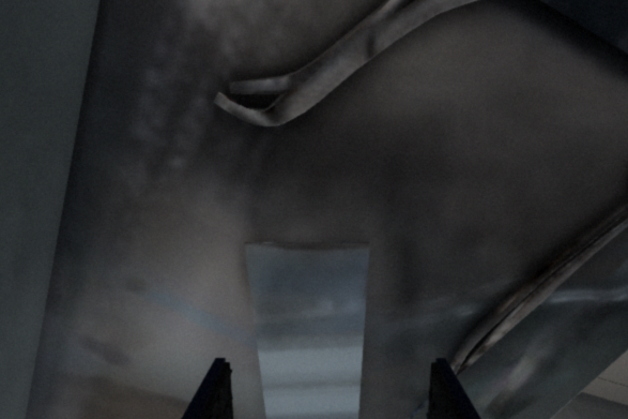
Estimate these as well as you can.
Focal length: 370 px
Relative to the end effector, the metal instrument at pixel 459,356 falls on the right.
From the end effector fingertips to the flat rectangular strip at pixel 310,322 it is 1.2 inches.
Out of point 287,290 and point 162,294, the TCP is closer to point 287,290.
To line up with the steel tweezers at pixel 516,315, the gripper must shift right.
Depth aside, aligning with point 430,315 needs a move of 1.8 inches right and 0.6 inches up.
The axial distance from the jaws to the metal instrument at pixel 459,356 is 1.2 inches.
